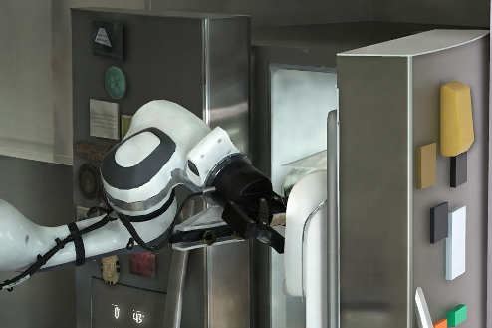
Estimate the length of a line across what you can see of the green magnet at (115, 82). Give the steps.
Physical span ≈ 5.3 cm
Edges: (115, 67), (115, 98)
Apparent span = 98 − 67 = 31 px
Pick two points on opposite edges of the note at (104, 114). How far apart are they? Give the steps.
Physical span ≈ 6.2 cm
Edges: (104, 100), (104, 137)
Apparent span = 137 − 100 = 37 px
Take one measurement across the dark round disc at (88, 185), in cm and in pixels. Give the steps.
Physical span ≈ 6.4 cm
Edges: (88, 163), (88, 200)
Apparent span = 200 − 163 = 37 px
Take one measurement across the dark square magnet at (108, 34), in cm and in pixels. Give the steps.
Physical span ≈ 6.2 cm
Edges: (108, 21), (108, 58)
Apparent span = 58 − 21 = 37 px
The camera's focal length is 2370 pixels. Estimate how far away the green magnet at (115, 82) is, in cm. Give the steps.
Depth = focal length × physical span ÷ apparent span = 2370 × 5.3 ÷ 31 = 405.2 cm
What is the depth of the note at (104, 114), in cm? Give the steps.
Depth = focal length × physical span ÷ apparent span = 2370 × 6.2 ÷ 37 = 397.1 cm
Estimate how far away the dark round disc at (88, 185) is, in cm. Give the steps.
Depth = focal length × physical span ÷ apparent span = 2370 × 6.4 ÷ 37 = 409.9 cm
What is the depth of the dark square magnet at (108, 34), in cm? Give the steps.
Depth = focal length × physical span ÷ apparent span = 2370 × 6.2 ÷ 37 = 397.1 cm
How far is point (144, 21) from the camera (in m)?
3.896
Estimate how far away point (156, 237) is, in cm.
337.5
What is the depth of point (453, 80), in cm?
317.1
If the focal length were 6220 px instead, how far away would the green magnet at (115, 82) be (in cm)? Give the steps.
Depth = focal length × physical span ÷ apparent span = 6220 × 5.3 ÷ 31 = 1063.4 cm
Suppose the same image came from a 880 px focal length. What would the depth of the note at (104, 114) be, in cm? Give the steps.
Depth = focal length × physical span ÷ apparent span = 880 × 6.2 ÷ 37 = 147.5 cm
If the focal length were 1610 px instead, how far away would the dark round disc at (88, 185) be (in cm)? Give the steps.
Depth = focal length × physical span ÷ apparent span = 1610 × 6.4 ÷ 37 = 278.5 cm
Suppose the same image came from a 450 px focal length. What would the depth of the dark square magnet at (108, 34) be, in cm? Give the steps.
Depth = focal length × physical span ÷ apparent span = 450 × 6.2 ÷ 37 = 75.4 cm
